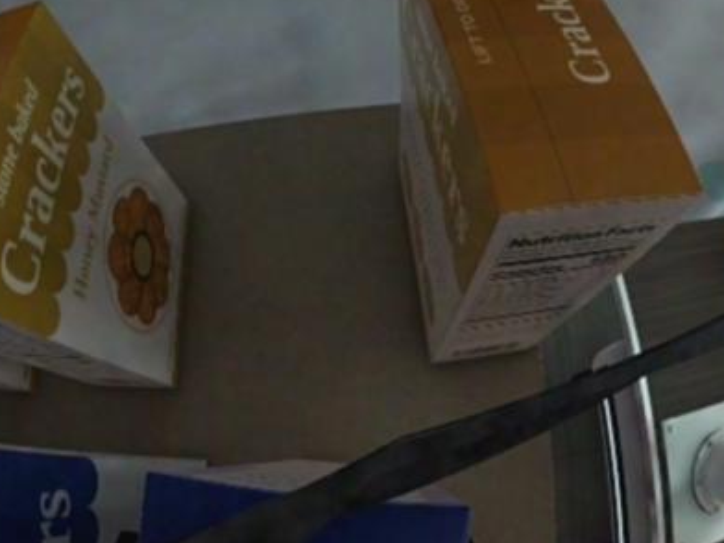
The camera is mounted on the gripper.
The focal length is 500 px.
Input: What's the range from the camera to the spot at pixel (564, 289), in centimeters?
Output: 18.7
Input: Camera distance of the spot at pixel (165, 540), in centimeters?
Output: 8.7
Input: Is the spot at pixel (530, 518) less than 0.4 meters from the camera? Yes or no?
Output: yes
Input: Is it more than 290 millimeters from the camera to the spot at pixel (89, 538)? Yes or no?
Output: no
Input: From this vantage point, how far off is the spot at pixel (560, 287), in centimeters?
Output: 18.4
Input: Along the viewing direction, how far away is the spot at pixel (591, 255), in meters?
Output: 0.154
